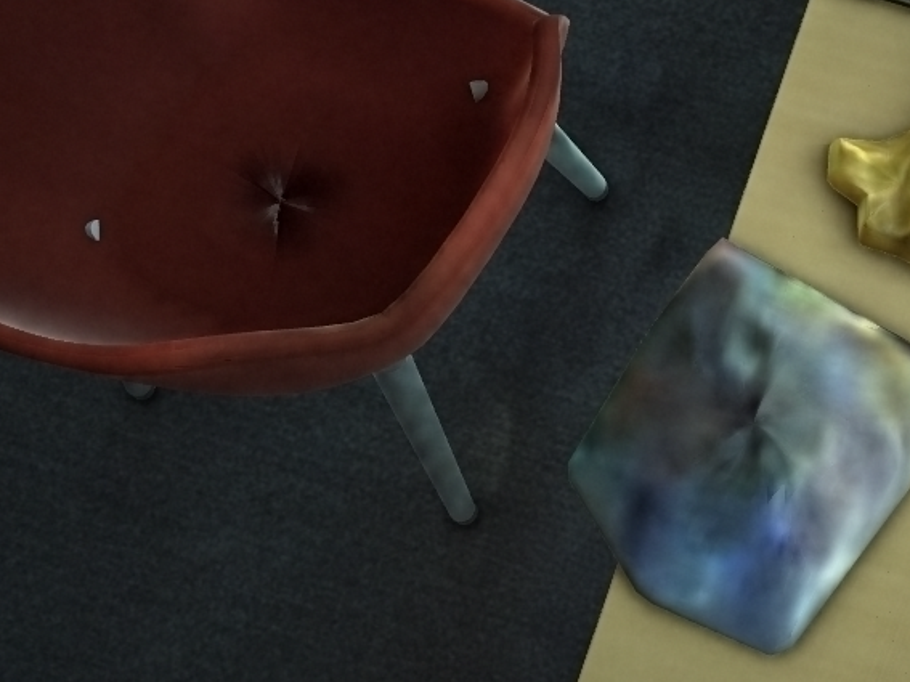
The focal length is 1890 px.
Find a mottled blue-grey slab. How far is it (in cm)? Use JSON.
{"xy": [674, 467], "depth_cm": 136.1}
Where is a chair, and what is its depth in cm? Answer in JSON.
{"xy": [174, 127], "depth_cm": 185.8}
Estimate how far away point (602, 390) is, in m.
2.12
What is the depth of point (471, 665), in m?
2.06
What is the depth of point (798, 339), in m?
1.38
